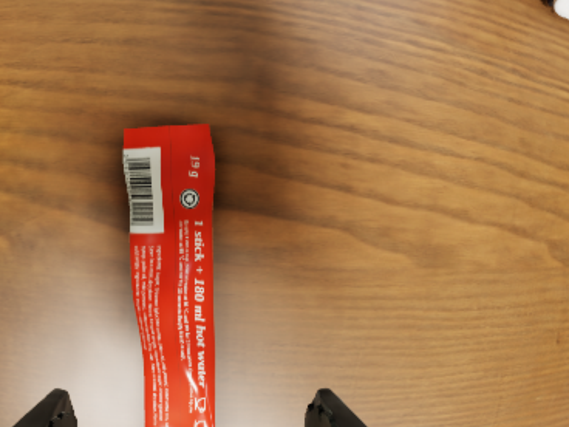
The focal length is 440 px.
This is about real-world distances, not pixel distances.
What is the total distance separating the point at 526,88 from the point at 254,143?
140 mm

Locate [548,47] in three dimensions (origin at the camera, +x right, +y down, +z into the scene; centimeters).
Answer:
(14.5, -8.5, 19.8)

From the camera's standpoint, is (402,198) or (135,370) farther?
(402,198)

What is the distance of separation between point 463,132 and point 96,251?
0.526 ft

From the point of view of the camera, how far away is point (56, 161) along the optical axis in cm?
15.1

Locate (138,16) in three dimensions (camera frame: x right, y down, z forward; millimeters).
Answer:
(-56, -80, 158)

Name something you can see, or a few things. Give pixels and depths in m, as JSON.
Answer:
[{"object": "red stick sachet", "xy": [163, 259], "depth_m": 0.150}]

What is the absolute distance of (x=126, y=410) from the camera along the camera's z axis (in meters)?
0.15

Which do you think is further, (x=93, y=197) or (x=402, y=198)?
(x=402, y=198)

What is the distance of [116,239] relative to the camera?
0.15 m

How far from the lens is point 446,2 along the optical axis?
18.6 centimetres

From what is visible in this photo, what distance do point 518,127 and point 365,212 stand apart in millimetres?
92

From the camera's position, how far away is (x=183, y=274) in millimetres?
149

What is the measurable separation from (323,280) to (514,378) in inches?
4.49

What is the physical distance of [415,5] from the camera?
18.2 centimetres

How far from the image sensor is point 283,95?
0.17 metres

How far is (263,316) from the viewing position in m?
0.17
